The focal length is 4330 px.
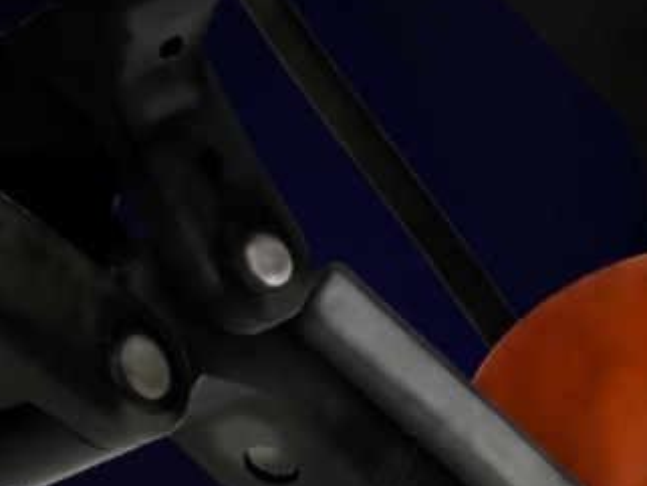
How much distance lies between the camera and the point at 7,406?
1.156ft

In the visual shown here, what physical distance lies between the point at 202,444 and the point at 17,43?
40mm

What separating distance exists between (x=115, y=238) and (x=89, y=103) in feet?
0.07

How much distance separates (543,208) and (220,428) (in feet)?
4.21

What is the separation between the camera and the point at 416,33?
5.110 feet

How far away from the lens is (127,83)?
0.36 metres

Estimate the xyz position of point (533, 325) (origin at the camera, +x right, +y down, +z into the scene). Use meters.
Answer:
(0.021, 0.008, 0.424)

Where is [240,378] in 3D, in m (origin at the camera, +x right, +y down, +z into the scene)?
(-0.007, 0.011, 0.368)

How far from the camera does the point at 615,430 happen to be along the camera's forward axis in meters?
0.41

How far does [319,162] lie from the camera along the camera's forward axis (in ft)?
5.02

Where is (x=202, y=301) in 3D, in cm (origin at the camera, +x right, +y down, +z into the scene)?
(-1.0, 0.5, 36.5)

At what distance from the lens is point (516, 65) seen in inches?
64.99

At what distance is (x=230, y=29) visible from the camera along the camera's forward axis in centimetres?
148.9

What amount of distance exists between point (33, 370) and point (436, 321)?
4.075ft

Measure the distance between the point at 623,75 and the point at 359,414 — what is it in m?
0.07

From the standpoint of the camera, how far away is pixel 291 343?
374 mm

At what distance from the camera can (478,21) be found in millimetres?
1619
